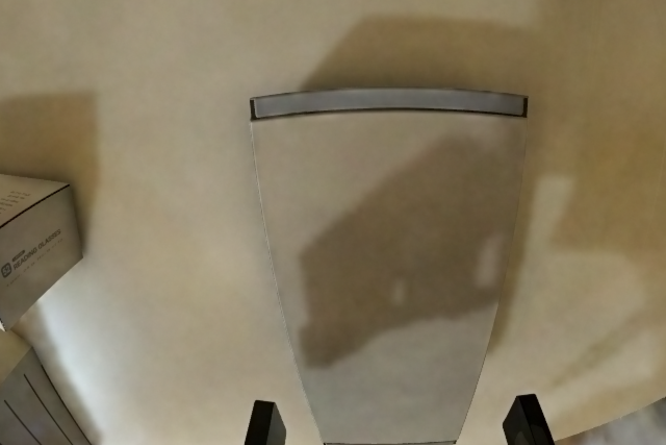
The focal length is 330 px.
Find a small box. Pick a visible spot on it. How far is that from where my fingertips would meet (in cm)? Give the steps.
Where the fingertips would meet: at (396, 392), depth ≈ 12.0 cm
Small box: at (379, 235), depth ≈ 9.5 cm
Ahead = object depth - fingertip depth = 9.5 - 12.0 = -2.5 cm
Right of the fingertips ≈ -0.8 cm
Down from the fingertips ≈ -5.8 cm
Distance = √(ahead² + right² + down²) = √((-2.5)² + (-0.8)² + (-5.8)²) = 6.4 cm
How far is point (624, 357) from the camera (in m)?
0.206
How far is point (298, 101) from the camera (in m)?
0.076
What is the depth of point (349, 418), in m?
0.145
